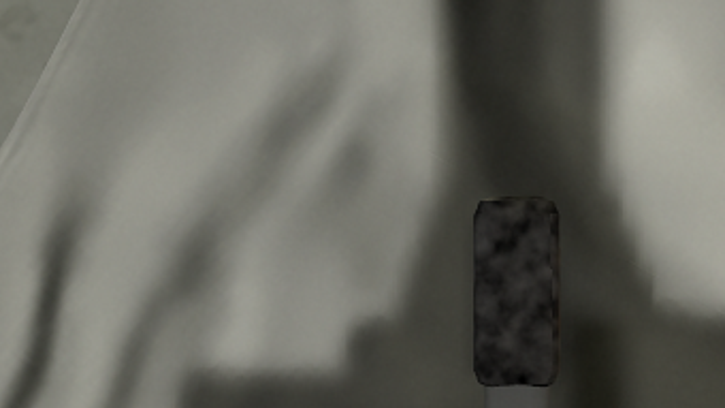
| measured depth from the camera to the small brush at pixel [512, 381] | 4.0 inches |
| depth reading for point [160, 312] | 6.4 inches |
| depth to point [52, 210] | 6.6 inches |
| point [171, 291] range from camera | 6.4 inches |
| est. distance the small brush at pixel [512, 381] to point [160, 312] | 3.0 inches |
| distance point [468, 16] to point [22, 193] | 3.0 inches |
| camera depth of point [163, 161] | 6.5 inches |
